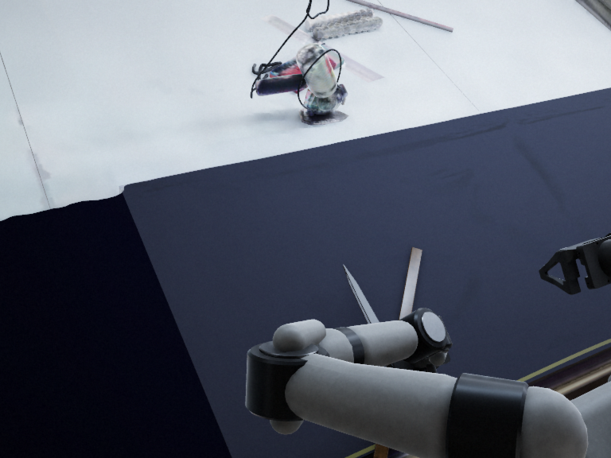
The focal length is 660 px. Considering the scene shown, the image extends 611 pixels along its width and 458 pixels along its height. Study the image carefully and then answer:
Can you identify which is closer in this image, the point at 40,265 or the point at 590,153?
the point at 40,265

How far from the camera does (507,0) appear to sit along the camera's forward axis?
2335 millimetres

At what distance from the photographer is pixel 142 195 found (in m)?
1.406

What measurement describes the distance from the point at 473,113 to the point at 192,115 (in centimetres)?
78.0

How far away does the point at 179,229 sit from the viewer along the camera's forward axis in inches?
53.55

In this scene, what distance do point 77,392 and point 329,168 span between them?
745mm

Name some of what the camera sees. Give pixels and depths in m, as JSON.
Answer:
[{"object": "ribbed rod", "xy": [369, 21], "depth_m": 2.017}, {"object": "long wooden ruler", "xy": [411, 288], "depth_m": 1.347}, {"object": "translucent flat strip", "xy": [367, 76], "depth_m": 1.872}]

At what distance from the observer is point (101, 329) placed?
3.896 ft

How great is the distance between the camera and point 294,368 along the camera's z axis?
667mm

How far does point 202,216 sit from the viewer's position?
139.2 centimetres

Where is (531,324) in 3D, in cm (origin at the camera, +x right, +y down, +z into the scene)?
(46.5, 19.6, 134.1)

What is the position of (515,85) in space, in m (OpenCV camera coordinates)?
(0.639, -0.436, 1.978)

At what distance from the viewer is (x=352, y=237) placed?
1.421 metres

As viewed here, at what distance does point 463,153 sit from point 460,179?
0.329 feet

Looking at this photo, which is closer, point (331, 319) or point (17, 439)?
point (17, 439)

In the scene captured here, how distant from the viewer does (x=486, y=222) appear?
1519 mm

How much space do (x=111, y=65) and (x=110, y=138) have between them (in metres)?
0.280

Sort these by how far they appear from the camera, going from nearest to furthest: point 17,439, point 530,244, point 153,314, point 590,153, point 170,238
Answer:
point 17,439, point 153,314, point 170,238, point 530,244, point 590,153
